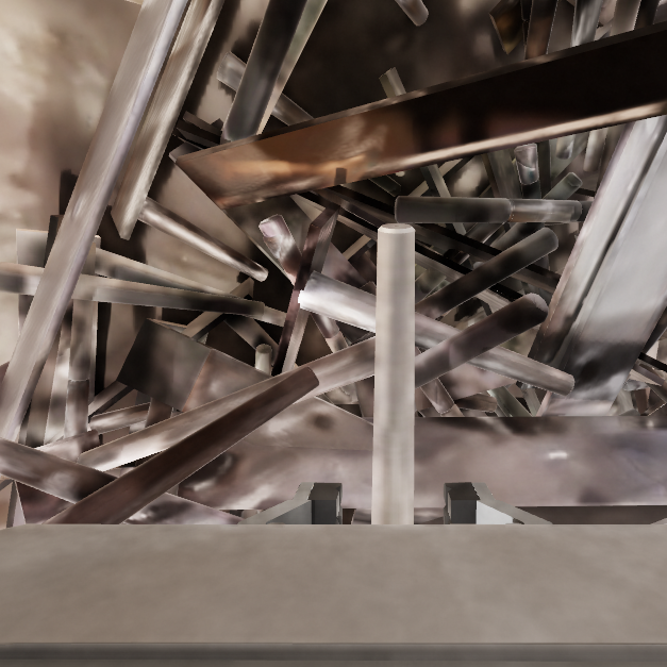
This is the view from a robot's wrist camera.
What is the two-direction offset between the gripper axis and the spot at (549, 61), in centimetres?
Right by 6.1 centimetres; up by 16.7 centimetres
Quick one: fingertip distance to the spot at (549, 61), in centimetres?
Roughly 17.9 centimetres
